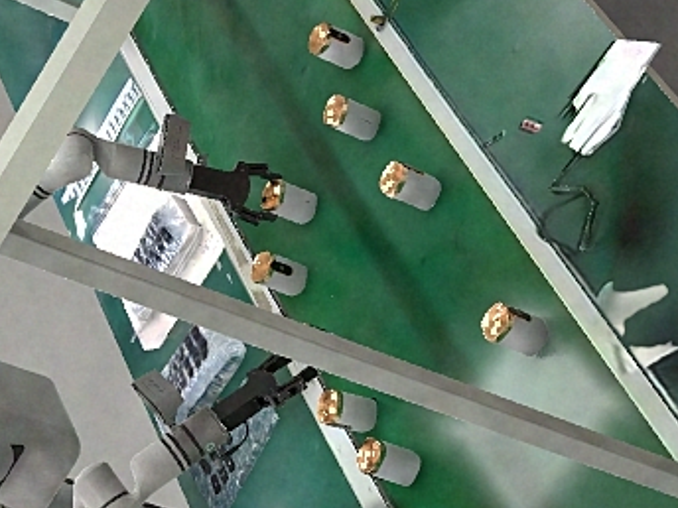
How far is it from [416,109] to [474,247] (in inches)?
12.70

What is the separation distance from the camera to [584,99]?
11.128 feet

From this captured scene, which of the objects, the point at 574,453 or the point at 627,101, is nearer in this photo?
the point at 574,453

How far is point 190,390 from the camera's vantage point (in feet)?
12.882

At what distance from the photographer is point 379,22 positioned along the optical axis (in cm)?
387.0

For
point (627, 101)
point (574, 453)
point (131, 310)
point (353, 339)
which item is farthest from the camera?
point (131, 310)

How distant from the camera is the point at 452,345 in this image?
3477 mm

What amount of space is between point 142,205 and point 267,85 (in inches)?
14.30

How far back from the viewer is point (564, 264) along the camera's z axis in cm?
331.8

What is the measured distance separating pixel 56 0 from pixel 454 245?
1.270 m

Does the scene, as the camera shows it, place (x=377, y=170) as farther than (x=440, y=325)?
Yes

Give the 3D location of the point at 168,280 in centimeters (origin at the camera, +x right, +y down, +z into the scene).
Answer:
(-17.6, 2.7, 250.8)

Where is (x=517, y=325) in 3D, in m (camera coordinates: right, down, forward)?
(0.239, 0.097, 3.276)

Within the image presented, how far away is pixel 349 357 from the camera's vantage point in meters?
2.618

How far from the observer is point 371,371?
263.8cm

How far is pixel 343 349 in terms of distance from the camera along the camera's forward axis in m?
2.621

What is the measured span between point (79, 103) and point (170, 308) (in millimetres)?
274

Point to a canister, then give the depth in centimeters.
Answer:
(290, 197), 385.3 centimeters
